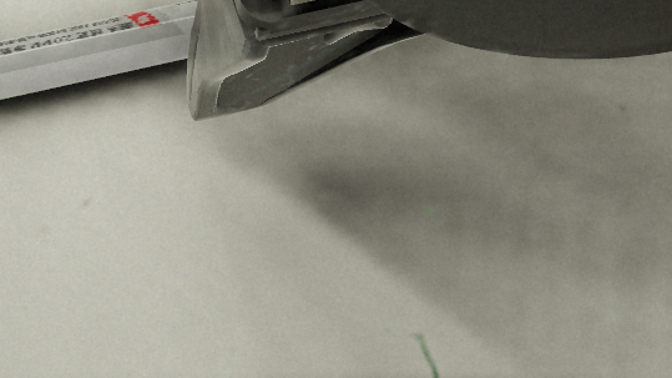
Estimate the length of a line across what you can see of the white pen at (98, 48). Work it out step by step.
Real size ≈ 1.0 cm
Endpoints: (93, 21), (104, 75)
Size in the image = sqrt((104 - 93)^2 + (75 - 21)^2) = 55 px
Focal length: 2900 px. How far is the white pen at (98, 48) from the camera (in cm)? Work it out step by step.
Distance from the camera = focal length * real size / size in the image = 2900 * 1.0 / 55 = 52.7 cm
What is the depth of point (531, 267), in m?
0.540
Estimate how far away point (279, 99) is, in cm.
55.1
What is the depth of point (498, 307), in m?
0.536
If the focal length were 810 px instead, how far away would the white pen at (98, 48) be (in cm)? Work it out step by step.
Distance from the camera = focal length * real size / size in the image = 810 * 1.0 / 55 = 14.7 cm
